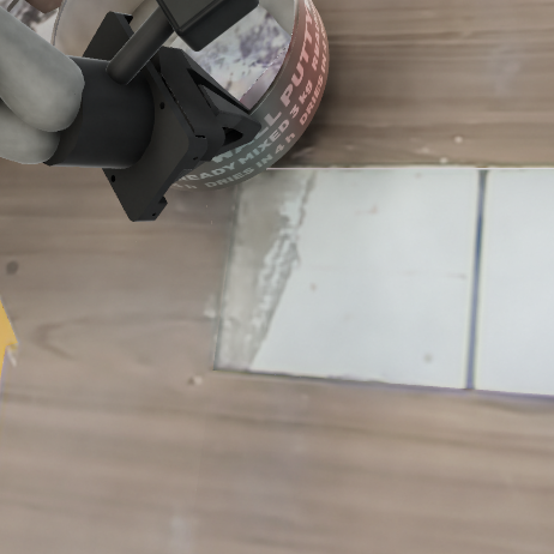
**Question:** Report the depth value at pixel (525, 336). Round it.
**Answer:** 0.59 m.

**Question:** What distance is pixel (380, 321) from the camera at? Round it.
**Answer:** 0.62 m.

**Question:** Find out if pixel (319, 451) is farther than 1 m from the camera
**Answer:** No.

**Question:** In three-dimensional space, how far apart are pixel (380, 321) and pixel (192, 234)? Round it.
**Answer:** 0.16 m.

**Question:** Estimate the camera's range to pixel (287, 336). Round it.
**Answer:** 0.64 m.

**Question:** How far away from the viewer does pixel (468, 168) sit? Round it.
**Answer:** 0.63 m.

**Question:** What's the 3D distance pixel (319, 451) to pixel (315, 552)? Round it.
**Answer:** 0.06 m.

